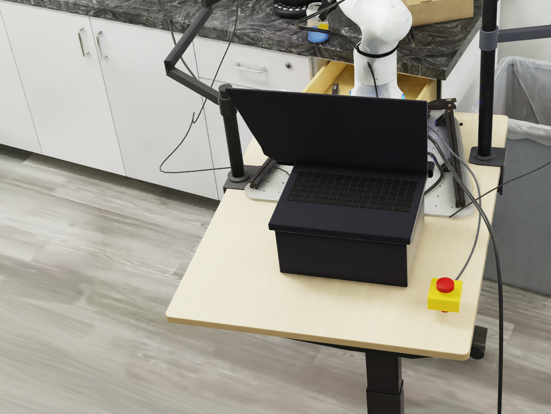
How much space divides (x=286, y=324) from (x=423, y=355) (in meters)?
0.305

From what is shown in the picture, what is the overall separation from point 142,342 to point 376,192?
4.681 ft

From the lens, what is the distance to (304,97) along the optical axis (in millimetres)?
2291

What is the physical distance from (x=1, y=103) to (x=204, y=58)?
1109 mm

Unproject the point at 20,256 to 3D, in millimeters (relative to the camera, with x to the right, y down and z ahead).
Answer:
(-974, 187, 3854)

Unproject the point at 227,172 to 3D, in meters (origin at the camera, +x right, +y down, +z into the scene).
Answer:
(-0.179, -0.128, 3.742)

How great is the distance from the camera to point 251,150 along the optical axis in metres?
2.750

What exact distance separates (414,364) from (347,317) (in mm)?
1118

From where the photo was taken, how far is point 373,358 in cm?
226.6

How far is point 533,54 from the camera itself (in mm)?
3544

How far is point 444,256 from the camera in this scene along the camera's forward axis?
7.667ft

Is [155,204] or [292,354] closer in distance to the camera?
[292,354]

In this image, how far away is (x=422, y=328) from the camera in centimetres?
216.4

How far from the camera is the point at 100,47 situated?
3611mm

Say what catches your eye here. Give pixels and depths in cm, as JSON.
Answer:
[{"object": "laptop", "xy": [336, 189], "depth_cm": 231.8}, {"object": "cabinet door", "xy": [51, 60], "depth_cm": 381.6}]

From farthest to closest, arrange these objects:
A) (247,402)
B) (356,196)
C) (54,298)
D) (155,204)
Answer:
(155,204) > (54,298) > (247,402) > (356,196)

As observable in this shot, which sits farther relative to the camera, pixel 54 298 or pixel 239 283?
pixel 54 298

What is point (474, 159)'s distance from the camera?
2.608 m
